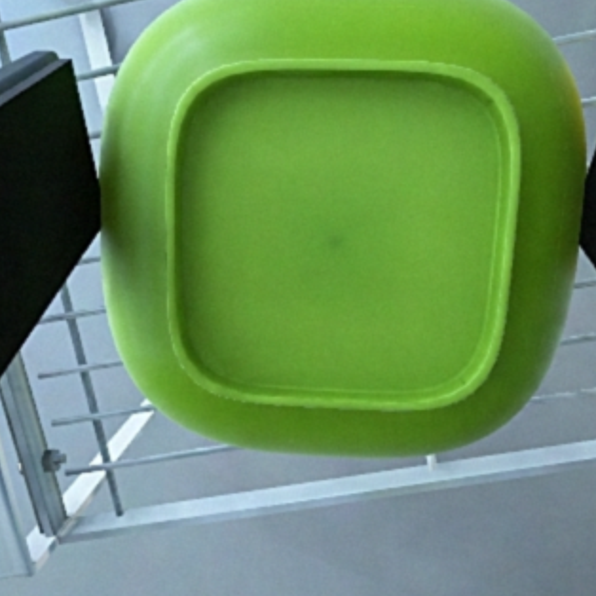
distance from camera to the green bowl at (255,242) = 8.1 centimeters
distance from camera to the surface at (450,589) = 35.1 centimeters
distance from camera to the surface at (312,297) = 8.2 centimeters
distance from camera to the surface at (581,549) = 34.2 centimeters
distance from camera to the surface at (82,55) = 29.8 centimeters
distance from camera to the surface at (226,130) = 7.8 centimeters
